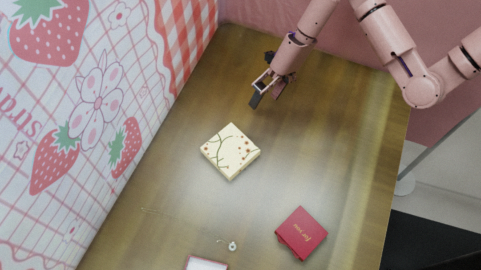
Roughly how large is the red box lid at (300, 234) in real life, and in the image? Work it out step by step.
Actual size ≈ 8.5 cm
Opposite edges: (285, 219), (314, 248)
Apparent size = √((314 - 285)² + (248 - 219)²) = 41 px
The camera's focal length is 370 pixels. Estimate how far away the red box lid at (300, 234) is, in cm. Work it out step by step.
Distance from the camera = focal length × actual size / apparent size = 370 × 8.5 / 41 = 76.7 cm
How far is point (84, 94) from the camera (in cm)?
57.7
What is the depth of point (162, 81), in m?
0.834
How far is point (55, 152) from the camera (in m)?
0.543
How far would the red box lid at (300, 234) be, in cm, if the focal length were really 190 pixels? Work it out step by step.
Distance from the camera = focal length × actual size / apparent size = 190 × 8.5 / 41 = 39.4 cm
